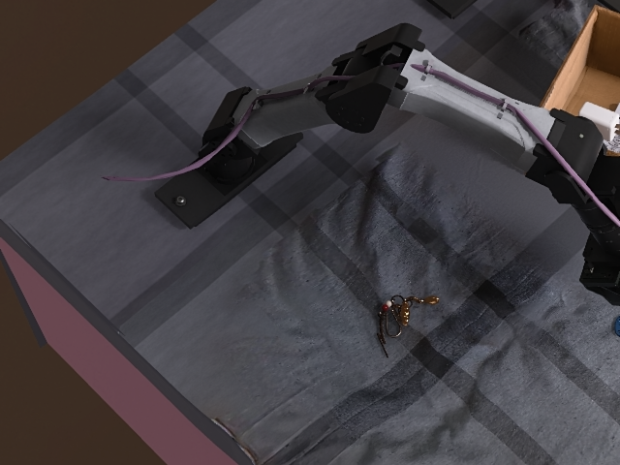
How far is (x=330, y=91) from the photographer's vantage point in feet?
5.912

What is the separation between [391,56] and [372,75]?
38mm

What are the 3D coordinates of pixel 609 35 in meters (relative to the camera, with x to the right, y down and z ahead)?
(0.414, -0.272, 2.139)

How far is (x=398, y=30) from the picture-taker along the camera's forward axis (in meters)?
1.756

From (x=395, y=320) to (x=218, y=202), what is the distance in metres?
0.292

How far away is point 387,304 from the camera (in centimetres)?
201.4

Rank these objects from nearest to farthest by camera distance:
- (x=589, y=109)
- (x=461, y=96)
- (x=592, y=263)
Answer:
(x=461, y=96), (x=592, y=263), (x=589, y=109)

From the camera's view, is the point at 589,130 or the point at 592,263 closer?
the point at 589,130

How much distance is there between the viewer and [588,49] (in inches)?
85.66

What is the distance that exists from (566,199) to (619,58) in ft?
1.534

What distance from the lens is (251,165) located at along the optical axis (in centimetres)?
210.6

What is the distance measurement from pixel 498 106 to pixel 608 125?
368mm

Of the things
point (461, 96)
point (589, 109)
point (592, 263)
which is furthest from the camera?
point (589, 109)

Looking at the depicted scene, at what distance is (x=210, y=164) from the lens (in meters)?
2.080

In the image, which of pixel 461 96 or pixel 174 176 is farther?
pixel 174 176

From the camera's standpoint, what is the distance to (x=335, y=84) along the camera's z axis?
1804mm

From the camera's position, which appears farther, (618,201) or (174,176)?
(174,176)

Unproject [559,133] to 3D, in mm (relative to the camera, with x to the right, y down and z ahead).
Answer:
(279, -111, 1736)

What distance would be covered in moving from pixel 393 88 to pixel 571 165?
215 mm

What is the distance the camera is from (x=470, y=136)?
1.766 meters

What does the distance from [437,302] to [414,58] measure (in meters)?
0.399

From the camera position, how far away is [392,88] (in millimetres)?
1720

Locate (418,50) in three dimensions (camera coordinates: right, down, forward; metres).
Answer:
(0.123, -0.205, 1.746)
